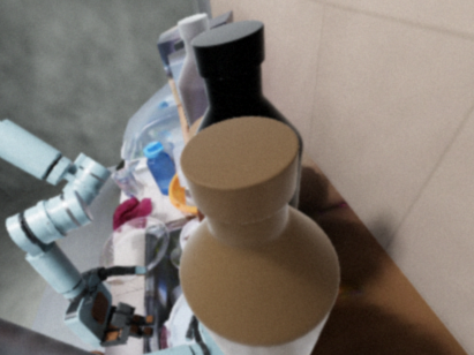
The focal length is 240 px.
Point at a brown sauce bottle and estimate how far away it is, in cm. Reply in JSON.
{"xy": [257, 318], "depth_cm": 9.1}
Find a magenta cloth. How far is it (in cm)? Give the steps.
Location: (125, 209)
Edge pixels: (113, 218), (150, 202)
Span in pixels = sqrt((150 - 113)^2 + (218 - 202)^2) = 40 px
Actual span: about 17.1 cm
Distance = focal length * actual span / span in pixels = 240 * 17.1 / 40 = 102.6 cm
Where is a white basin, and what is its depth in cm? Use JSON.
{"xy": [165, 342], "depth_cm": 61.6}
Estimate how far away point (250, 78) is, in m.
0.126
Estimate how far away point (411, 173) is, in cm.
20.8
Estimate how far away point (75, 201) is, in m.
0.379
